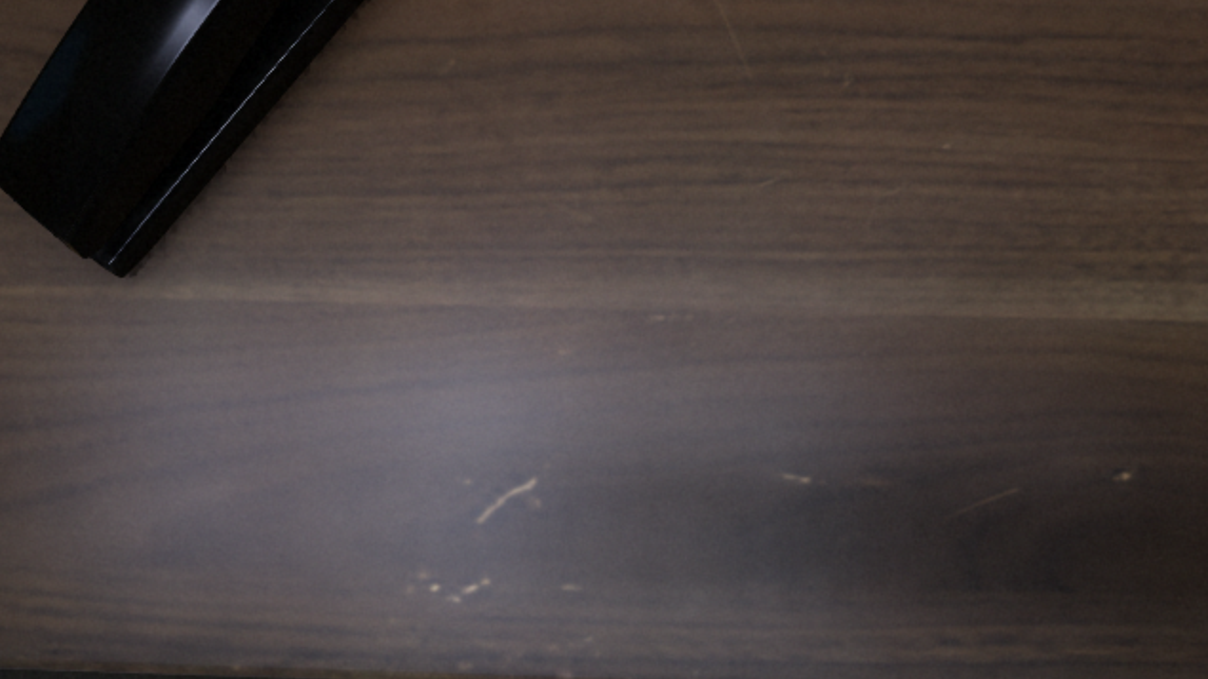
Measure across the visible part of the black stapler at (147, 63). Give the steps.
Physical size: about 5.7 cm
Endpoints: (82, 7), (241, 143)
Size in the image = sqrt((241 - 82)^2 + (143 - 7)^2) = 209 px
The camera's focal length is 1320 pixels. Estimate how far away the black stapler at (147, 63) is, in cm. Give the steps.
Distance from the camera = focal length * physical size / size in the image = 1320 * 5.7 / 209 = 36.0 cm
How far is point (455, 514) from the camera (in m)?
0.380
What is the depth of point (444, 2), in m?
0.381
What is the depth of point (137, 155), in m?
0.345
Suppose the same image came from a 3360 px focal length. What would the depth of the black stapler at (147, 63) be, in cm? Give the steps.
Distance from the camera = focal length * physical size / size in the image = 3360 * 5.7 / 209 = 91.6 cm
